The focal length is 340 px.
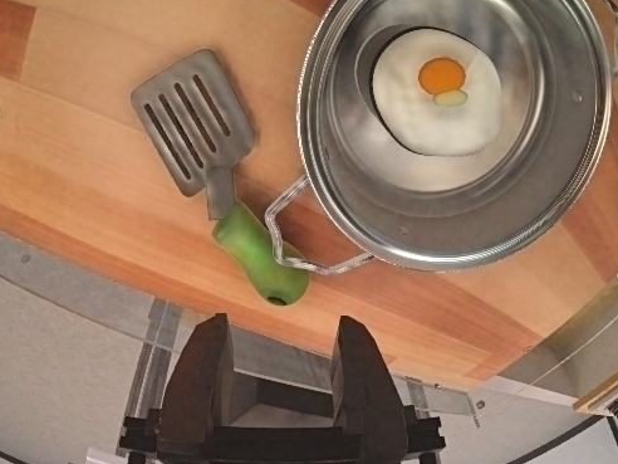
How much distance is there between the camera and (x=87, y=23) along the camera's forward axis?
77mm

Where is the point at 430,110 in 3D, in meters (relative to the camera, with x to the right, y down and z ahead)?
(0.029, -0.029, 0.076)

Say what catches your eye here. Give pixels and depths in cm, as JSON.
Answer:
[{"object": "green handled utensil", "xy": [236, 146], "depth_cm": 10.5}]

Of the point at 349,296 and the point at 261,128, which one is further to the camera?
the point at 349,296

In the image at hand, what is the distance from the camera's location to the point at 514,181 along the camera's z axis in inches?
4.48

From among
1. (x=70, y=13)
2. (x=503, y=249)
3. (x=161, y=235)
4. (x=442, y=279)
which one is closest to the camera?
(x=70, y=13)

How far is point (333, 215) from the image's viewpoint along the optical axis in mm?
92

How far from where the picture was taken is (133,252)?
0.131 metres

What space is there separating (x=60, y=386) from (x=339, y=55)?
73.13 inches

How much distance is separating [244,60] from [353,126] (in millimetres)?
40

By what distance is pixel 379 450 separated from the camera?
75mm

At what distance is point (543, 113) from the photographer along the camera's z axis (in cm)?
10.1

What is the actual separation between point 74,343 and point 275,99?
133.9 centimetres

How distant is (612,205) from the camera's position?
0.431 ft

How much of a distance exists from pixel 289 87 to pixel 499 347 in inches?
8.09

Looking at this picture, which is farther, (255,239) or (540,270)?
(540,270)

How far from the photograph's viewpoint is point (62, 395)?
51.32 inches

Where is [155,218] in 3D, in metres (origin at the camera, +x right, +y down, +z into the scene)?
(-0.059, -0.006, 0.122)
